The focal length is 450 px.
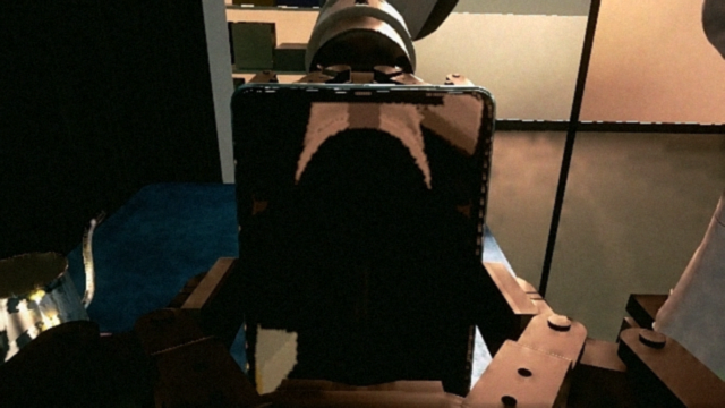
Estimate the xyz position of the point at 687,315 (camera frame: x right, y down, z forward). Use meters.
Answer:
(0.325, 0.112, 0.454)

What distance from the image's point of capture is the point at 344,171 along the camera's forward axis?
0.13 metres

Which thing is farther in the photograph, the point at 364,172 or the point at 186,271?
the point at 186,271

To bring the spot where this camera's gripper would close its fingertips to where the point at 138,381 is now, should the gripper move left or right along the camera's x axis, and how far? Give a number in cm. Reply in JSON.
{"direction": "left", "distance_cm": 4.9}

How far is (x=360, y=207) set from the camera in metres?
0.14

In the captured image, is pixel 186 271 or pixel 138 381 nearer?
pixel 138 381

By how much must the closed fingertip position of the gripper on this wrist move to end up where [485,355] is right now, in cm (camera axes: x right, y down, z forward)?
(13.0, 13.2, 32.4)

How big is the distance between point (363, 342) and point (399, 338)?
12 mm

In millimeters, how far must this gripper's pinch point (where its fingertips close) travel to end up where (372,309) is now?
12

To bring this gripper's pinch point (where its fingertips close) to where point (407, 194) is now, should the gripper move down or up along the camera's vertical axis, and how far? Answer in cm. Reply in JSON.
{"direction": "up", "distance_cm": 3.0}

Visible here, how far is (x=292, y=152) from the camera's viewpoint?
0.13 m

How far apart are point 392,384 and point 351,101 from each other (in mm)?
76

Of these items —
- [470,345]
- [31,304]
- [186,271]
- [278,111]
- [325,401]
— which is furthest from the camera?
[186,271]

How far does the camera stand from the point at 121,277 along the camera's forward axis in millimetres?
589

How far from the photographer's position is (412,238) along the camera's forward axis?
13.9 centimetres

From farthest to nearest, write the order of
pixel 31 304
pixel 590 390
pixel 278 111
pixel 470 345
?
pixel 31 304, pixel 470 345, pixel 278 111, pixel 590 390

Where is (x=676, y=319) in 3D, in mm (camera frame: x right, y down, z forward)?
(323, 118, 466)

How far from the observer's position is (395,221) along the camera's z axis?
137 mm

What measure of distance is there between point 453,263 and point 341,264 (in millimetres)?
35

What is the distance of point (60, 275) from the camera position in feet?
1.11

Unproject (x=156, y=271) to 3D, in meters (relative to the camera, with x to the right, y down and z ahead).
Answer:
(-0.273, 0.090, 0.602)

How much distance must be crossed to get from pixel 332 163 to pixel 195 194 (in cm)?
75.6

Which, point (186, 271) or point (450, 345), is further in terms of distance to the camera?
point (186, 271)

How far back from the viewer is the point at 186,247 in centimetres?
65.9

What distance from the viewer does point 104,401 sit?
9.9cm

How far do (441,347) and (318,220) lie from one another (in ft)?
0.19
